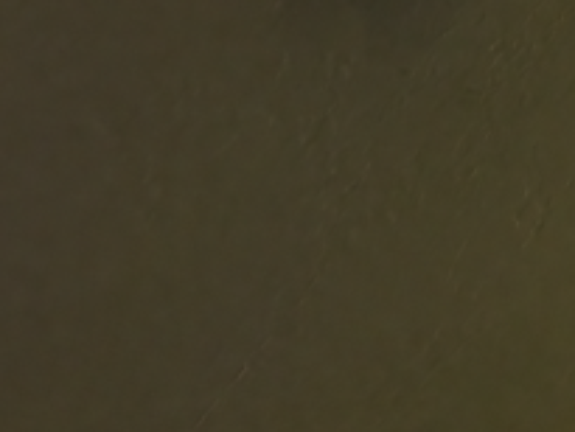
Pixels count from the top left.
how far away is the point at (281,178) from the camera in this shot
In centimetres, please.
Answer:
Roughly 38.7 cm.
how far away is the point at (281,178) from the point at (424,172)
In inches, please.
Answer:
They're about 2.3 in apart.
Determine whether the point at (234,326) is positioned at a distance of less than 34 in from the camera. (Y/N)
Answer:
Y
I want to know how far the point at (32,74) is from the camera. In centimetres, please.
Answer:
Roughly 34.2 cm.
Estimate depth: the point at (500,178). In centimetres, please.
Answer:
It's about 40.5 cm away.
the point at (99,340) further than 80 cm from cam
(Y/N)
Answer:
N
